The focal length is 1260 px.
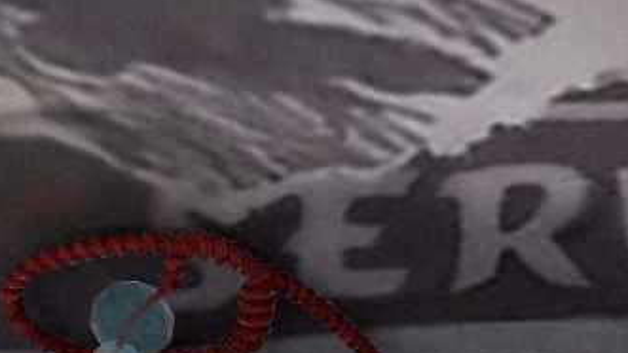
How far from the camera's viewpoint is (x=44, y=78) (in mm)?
99

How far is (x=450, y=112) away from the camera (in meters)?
0.11

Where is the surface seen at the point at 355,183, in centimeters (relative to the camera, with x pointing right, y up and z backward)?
(0.4, -0.1, -11.0)

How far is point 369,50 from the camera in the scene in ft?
0.33

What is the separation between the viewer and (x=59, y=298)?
0.378 ft

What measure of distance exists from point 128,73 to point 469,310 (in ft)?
0.14

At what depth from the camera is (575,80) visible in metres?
0.10

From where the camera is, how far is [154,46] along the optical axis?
0.10m

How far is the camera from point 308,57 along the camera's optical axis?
0.329 feet

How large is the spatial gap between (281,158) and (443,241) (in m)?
0.02

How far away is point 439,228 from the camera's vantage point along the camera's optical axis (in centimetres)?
11.6

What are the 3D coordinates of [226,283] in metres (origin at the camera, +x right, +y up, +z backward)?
(-0.008, -0.010, -0.116)

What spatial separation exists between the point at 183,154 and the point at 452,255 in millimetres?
28

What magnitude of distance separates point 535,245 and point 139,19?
44 mm
